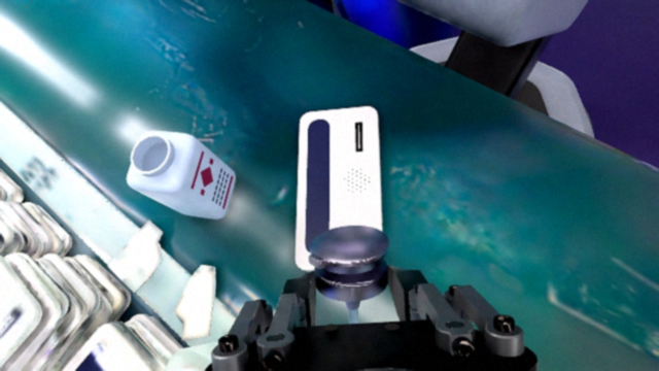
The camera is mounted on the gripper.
Find the depth of the silver cap located at [343, 265].
(a) 20.2 cm
(b) 42.2 cm
(c) 29.2 cm
a
How far away does the white paper scrap located at [200, 305] sit from the point where this was shot?
(a) 37.6 cm
(b) 61.7 cm
a
The white rail located at [32, 154]: how much farther than the spot at [436, 112]?
(a) 2.1 cm
(b) 7.5 cm
(c) 3.9 cm
(d) 1.1 cm
b
